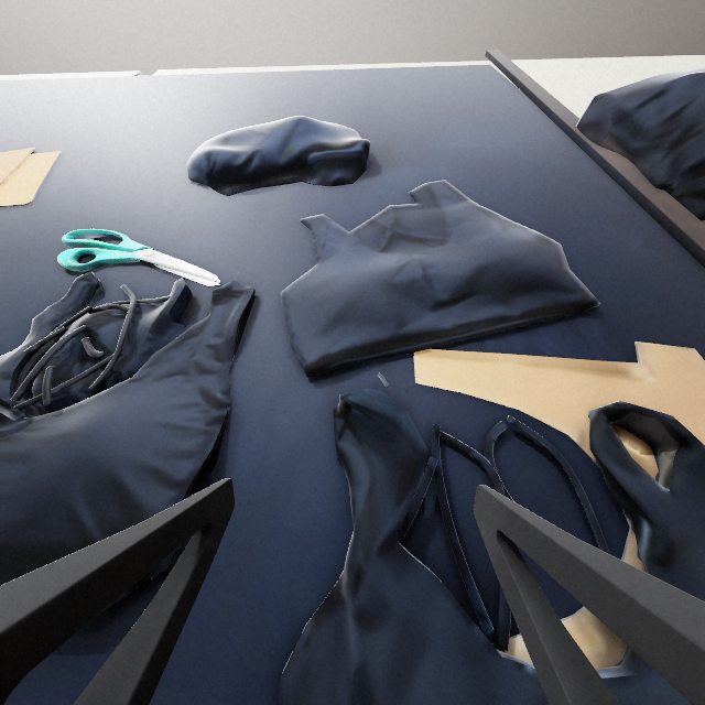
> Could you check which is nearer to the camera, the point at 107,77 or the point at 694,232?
point at 694,232
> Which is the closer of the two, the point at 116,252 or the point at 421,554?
point at 421,554
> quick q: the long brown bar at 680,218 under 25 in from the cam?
yes
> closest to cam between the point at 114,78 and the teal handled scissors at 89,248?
teal handled scissors at 89,248
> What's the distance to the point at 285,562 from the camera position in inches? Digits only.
6.1
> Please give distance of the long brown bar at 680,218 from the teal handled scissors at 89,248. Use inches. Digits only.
30.6
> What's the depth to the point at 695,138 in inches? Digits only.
11.9
